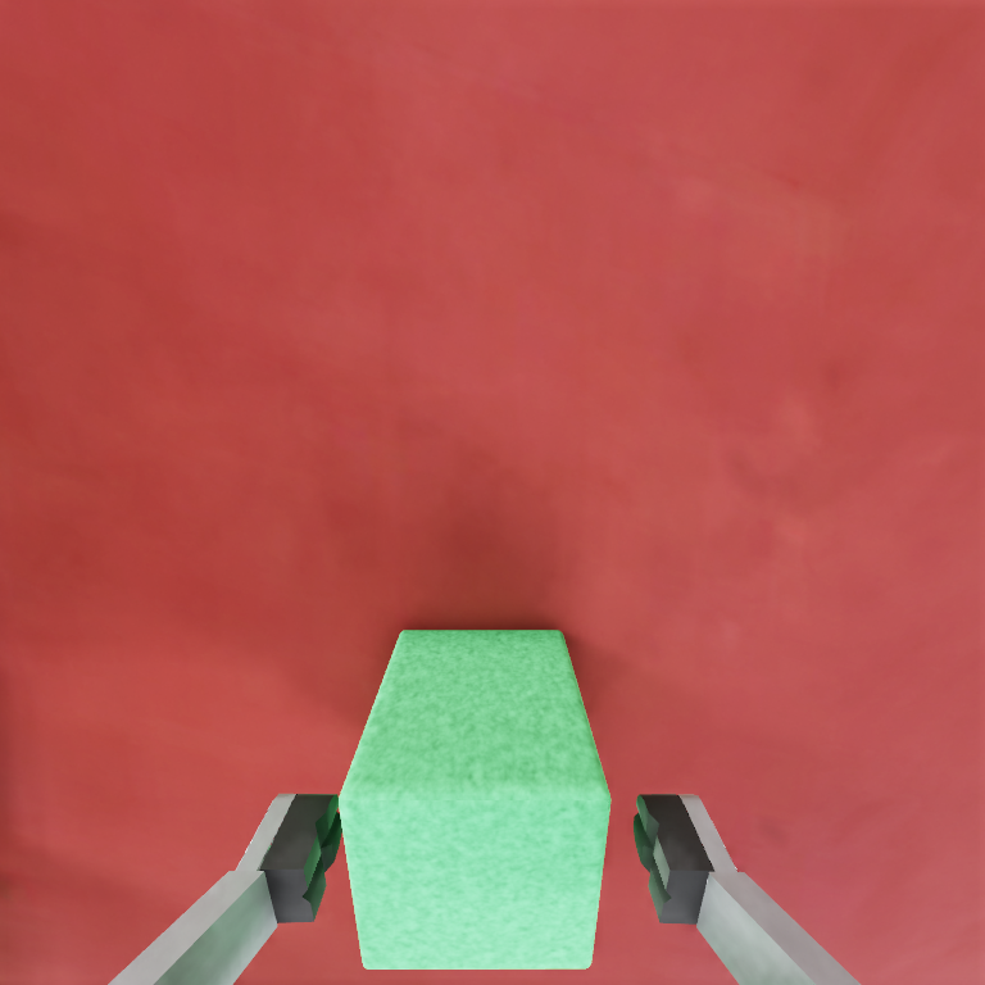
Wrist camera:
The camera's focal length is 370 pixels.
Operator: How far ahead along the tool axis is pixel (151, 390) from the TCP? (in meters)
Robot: About 0.038 m
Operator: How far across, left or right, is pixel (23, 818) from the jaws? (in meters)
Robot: Left: 0.192 m
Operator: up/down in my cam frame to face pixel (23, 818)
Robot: Down
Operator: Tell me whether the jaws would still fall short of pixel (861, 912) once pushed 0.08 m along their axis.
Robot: No
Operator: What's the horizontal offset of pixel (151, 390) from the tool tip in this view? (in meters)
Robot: Left: 0.097 m
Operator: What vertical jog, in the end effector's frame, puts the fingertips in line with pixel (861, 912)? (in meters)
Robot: Down: 0.125 m
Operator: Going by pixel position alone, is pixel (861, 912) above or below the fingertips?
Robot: Below
